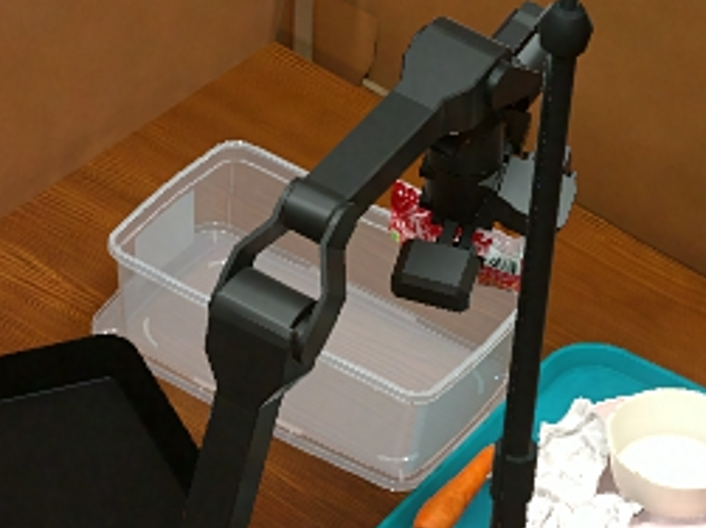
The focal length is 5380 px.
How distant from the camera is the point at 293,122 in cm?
468.2

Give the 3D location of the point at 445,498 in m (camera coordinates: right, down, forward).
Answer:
(0.074, 0.187, 4.278)

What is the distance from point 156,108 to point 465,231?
25.38 inches

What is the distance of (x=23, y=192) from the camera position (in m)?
4.552

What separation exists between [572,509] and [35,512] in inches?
16.83

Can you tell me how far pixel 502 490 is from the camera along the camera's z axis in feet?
11.935

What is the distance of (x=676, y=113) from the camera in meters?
4.497

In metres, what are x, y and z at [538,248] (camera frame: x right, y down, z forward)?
(0.121, -0.010, 3.518)

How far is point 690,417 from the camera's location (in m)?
4.379

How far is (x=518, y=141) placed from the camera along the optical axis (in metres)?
4.119

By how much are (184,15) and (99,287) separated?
0.274 meters

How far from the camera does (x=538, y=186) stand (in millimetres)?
3486

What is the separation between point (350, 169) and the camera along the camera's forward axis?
12.668 feet
